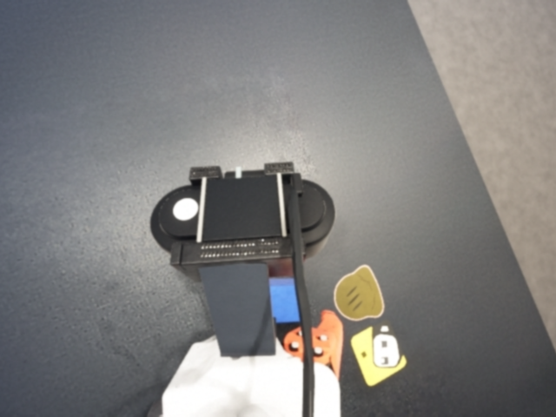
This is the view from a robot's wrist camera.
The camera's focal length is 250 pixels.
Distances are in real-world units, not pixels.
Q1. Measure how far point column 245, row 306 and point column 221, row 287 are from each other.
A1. 0.011 m

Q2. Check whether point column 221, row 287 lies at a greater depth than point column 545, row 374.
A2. nope

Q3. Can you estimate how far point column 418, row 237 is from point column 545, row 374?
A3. 0.205 m

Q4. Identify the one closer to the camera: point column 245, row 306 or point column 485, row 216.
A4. point column 245, row 306

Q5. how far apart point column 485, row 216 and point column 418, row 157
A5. 0.099 m

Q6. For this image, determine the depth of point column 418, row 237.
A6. 0.255 m

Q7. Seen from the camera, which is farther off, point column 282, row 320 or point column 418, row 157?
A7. point column 418, row 157

